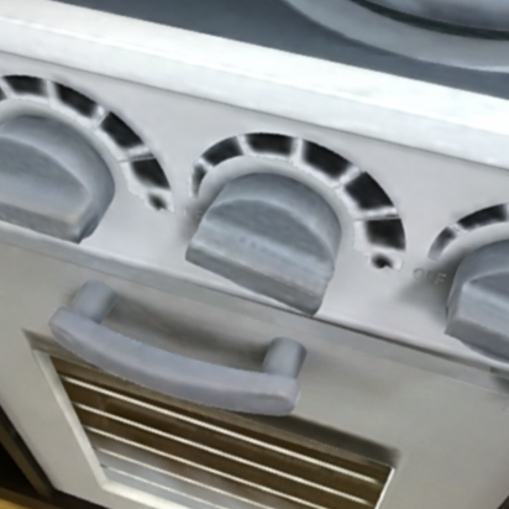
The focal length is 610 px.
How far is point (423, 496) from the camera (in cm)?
28.9
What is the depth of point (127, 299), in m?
0.242
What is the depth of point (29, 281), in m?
0.256
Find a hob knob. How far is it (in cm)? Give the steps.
Location: (73, 201)
Opposite edges: (21, 225), (55, 121)
Apparent span = √((55 − 21)² + (225 − 121)²) = 109 px
Actual span ≈ 3.2 cm
Depth = focal length × actual span ÷ apparent span = 610 × 3.2 ÷ 109 = 17.9 cm
